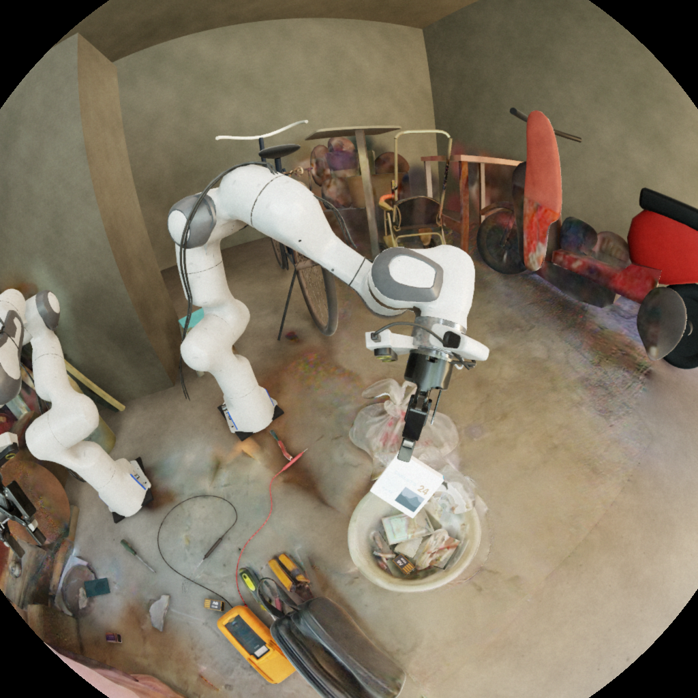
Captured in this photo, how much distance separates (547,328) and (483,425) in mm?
700

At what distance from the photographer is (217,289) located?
622mm

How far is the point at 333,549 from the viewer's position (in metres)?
0.550

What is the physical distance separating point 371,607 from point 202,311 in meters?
1.222

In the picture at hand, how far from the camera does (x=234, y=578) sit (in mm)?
490

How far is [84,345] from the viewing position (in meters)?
0.846

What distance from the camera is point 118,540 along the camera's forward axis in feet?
1.734

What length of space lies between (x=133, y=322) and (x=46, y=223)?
0.551 m

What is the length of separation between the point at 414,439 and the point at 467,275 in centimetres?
26.6

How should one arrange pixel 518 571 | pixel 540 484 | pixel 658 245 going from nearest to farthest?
pixel 518 571
pixel 540 484
pixel 658 245

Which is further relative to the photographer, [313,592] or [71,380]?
[71,380]

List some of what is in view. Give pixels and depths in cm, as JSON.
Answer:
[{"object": "pale green packet", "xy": [401, 524], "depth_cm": 56.5}, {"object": "dark grey tool case", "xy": [317, 634], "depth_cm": 28.9}, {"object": "white box", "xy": [412, 492], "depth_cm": 43.2}, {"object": "orange multimeter", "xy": [233, 624], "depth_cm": 36.8}]

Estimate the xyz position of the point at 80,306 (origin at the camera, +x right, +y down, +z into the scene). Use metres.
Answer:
(-1.027, -0.163, 0.771)

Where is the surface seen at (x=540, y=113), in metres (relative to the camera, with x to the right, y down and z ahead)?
(0.685, -0.840, 0.635)

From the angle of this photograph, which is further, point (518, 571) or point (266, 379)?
point (266, 379)

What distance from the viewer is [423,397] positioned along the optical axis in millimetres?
420

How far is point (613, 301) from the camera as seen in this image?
95.8 centimetres

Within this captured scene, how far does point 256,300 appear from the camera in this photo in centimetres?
170.0
